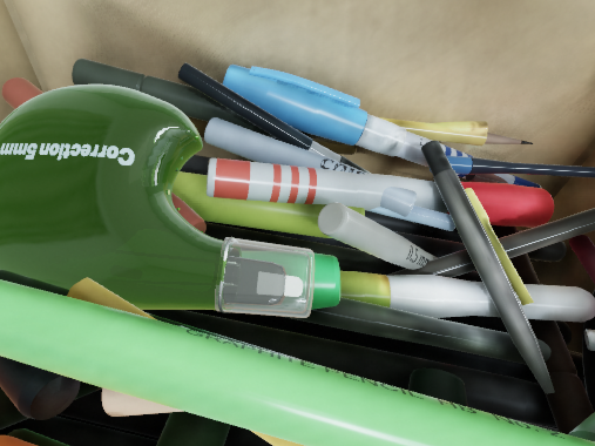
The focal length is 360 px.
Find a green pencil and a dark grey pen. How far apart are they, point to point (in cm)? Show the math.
Green pencil: pixel (103, 335), depth: about 4.6 cm
Dark grey pen: pixel (466, 203), depth: about 10.2 cm
Difference in the image plane: about 8.1 cm
Depth difference = 10.2 - 4.6 = 5.6 cm
Total distance = sqrt(difference in the image plane^2 + depth difference^2) = sqrt(8.1^2 + 5.6^2) = 9.8 cm
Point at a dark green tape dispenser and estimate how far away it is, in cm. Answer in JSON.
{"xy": [117, 150], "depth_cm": 7.6}
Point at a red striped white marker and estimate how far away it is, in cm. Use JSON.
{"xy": [282, 181], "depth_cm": 10.5}
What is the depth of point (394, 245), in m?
0.094
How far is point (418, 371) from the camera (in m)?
0.088
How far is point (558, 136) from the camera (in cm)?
12.7
